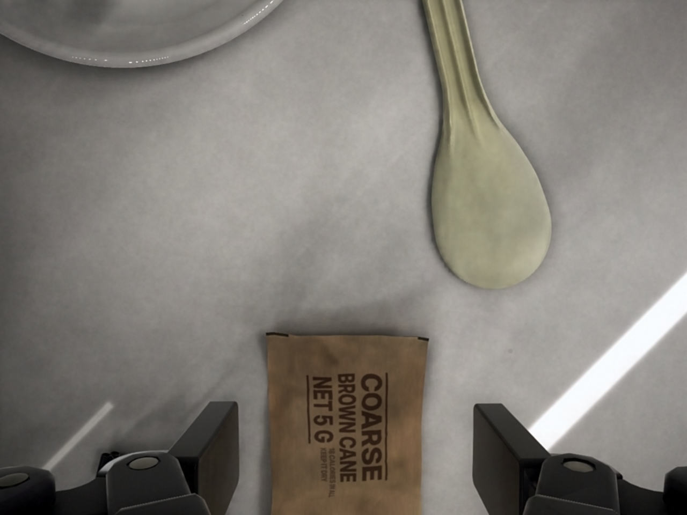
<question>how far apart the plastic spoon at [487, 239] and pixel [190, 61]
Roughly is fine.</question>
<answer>0.10 m</answer>
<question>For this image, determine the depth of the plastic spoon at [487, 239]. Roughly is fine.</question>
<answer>0.16 m</answer>
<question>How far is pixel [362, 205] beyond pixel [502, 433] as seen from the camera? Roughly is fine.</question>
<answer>0.05 m</answer>
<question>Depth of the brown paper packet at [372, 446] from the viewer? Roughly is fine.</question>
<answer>0.16 m</answer>
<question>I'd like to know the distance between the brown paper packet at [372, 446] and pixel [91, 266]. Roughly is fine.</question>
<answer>0.10 m</answer>
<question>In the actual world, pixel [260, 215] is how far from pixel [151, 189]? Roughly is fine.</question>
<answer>0.03 m</answer>
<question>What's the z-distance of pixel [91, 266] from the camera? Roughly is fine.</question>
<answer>0.16 m</answer>
